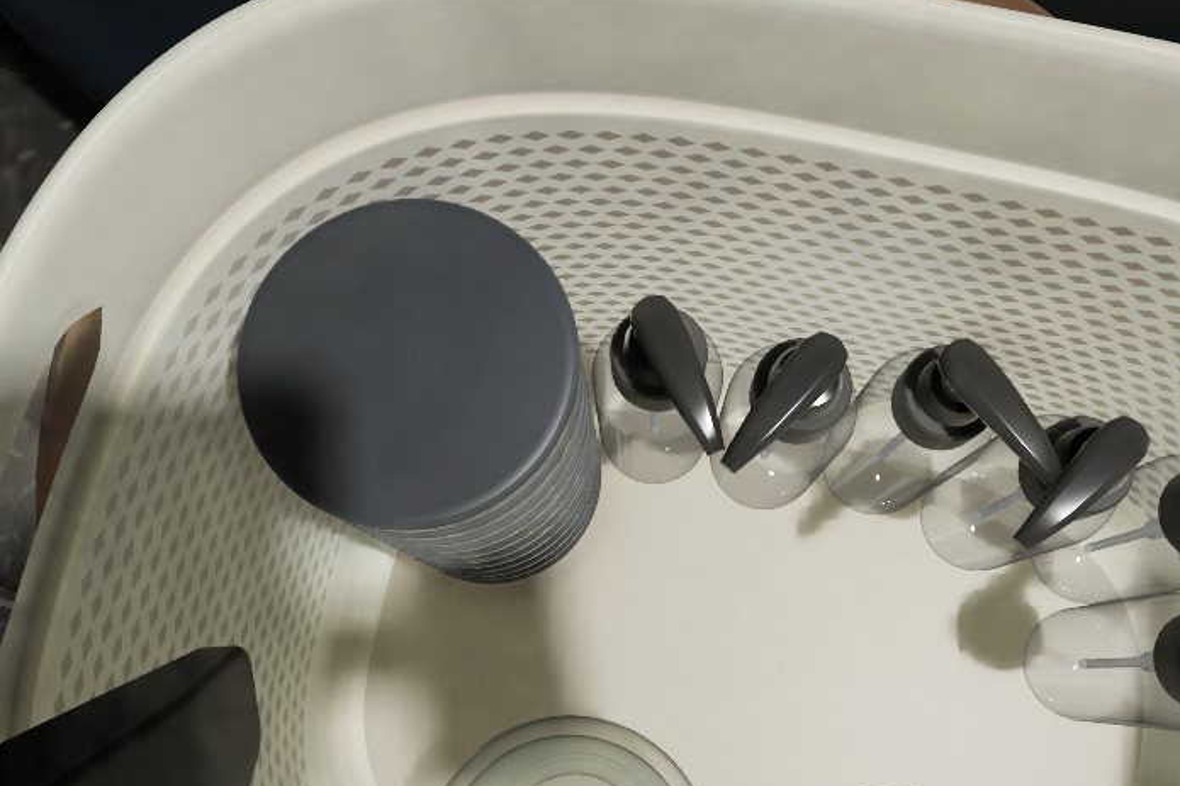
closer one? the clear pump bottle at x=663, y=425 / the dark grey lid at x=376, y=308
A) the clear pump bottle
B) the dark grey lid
B)
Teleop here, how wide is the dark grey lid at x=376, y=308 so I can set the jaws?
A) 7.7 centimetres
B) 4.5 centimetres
A)
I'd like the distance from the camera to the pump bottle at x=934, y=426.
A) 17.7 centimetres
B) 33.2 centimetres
B)
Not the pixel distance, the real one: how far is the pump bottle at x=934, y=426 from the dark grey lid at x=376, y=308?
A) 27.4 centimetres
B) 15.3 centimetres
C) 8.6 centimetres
B)
